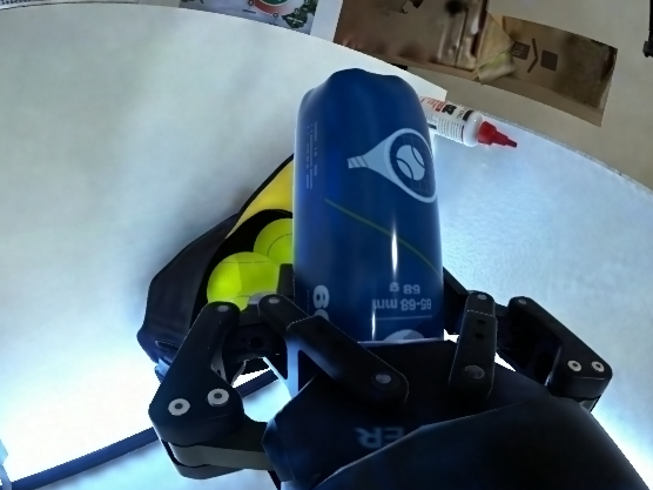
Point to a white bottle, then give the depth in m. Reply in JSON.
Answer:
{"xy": [445, 121], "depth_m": 0.326}

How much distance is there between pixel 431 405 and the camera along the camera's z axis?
72 millimetres

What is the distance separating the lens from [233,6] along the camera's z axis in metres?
0.317

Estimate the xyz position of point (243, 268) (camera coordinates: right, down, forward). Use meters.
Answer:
(-0.059, 0.017, 0.226)

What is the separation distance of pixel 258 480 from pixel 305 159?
297 mm

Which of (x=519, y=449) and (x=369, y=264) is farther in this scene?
(x=369, y=264)

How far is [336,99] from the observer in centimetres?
13.9

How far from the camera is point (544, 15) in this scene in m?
0.846

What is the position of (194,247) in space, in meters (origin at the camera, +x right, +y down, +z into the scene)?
(-0.104, 0.001, 0.240)

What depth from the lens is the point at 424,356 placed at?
91mm

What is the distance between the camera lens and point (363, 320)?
0.390 feet

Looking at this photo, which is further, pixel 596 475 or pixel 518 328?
pixel 518 328

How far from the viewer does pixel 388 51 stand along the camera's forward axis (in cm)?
71.6

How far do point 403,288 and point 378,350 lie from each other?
0.034 meters

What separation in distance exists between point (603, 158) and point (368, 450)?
133.1cm

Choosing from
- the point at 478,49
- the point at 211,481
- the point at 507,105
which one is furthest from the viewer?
the point at 507,105

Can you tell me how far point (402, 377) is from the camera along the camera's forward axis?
73mm
